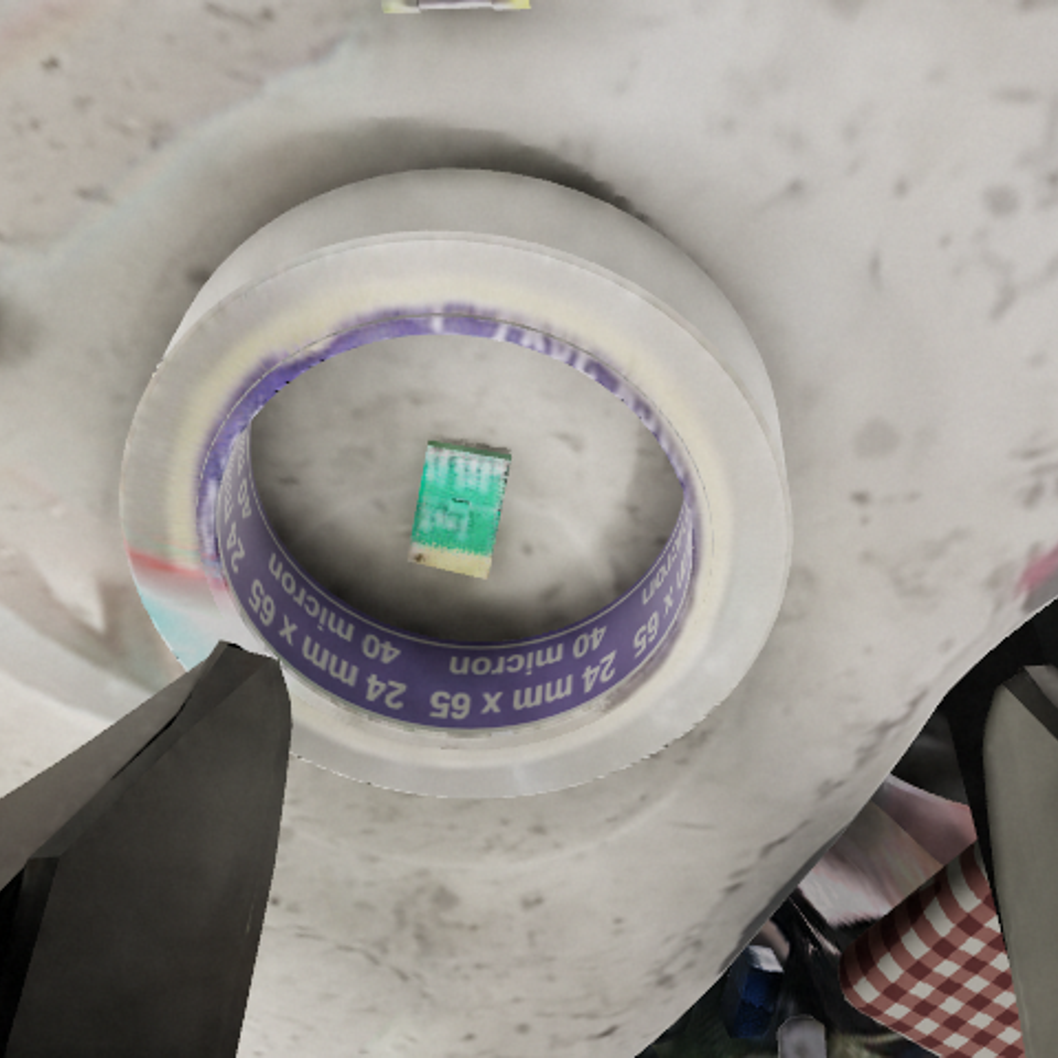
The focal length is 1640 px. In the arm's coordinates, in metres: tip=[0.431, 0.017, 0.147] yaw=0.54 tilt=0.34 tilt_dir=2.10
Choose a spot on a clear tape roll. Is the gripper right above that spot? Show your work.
Clear tape roll: at (391, 274)
Going straight down, the gripper lands at: (629, 157)
Offset right in the image ≈ -0.032 m
Offset up in the image ≈ -0.007 m
Image right, in the arm's axes = (cos(yaw), sin(yaw)) = (cos(0.54), sin(0.54)) = (0.858, 0.514)
Image up, in the arm's axes = (-sin(yaw), cos(yaw)) = (-0.514, 0.858)
Move = offset right * image right + offset up * image up = -0.032 * (0.858, 0.514) + (-0.007) * (-0.514, 0.858) = (-0.024, -0.022) m
New position = tip + move = (0.431, 0.017) + (-0.024, -0.022) = (0.407, -0.005) m
Distance to move = sqrt((-0.024)^2 + (-0.022)^2) = 0.033 m
Lined up (within 0.02 m)? 0.033 >= 0.02, so no
